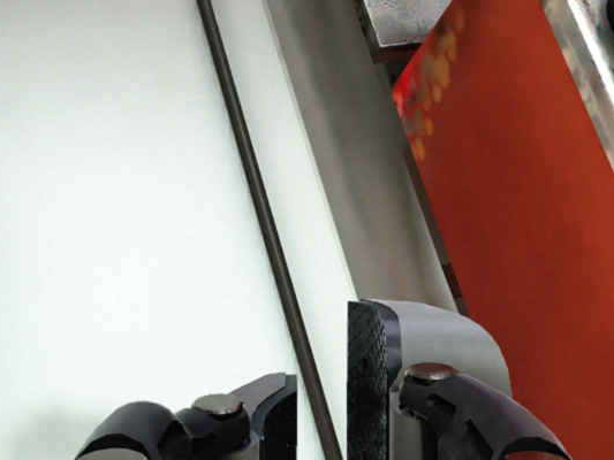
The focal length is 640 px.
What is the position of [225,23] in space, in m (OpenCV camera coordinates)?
(-0.032, -0.081, 0.252)

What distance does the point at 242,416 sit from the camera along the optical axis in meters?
0.094

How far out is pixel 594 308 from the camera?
0.187m

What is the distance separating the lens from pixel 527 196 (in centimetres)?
20.7

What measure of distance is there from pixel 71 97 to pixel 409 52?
5.55 inches

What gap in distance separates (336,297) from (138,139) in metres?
0.090

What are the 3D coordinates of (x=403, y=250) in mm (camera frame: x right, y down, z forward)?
(28, 6, 186)

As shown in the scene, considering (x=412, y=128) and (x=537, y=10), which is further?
(x=412, y=128)

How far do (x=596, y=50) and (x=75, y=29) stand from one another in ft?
0.580

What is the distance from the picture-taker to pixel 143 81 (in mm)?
235

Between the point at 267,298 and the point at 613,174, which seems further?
the point at 267,298

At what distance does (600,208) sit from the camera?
17.8 cm

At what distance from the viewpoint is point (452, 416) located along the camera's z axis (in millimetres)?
85

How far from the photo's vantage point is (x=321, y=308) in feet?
0.733

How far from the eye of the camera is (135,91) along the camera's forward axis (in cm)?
23.3

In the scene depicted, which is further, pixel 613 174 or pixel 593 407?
pixel 593 407

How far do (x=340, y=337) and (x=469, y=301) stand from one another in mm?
62
